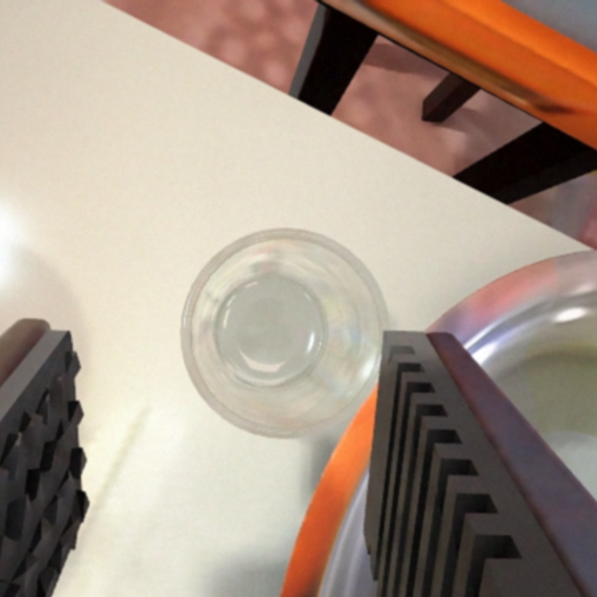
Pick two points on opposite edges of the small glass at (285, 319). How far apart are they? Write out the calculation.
Real size ≈ 4.8 cm
Edge pixels: (261, 436), (304, 230)
Size in the image = √((304 − 261)² + (436 − 230)²) = 210 px
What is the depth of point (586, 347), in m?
0.22
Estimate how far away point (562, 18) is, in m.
0.20
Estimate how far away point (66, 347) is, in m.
0.07
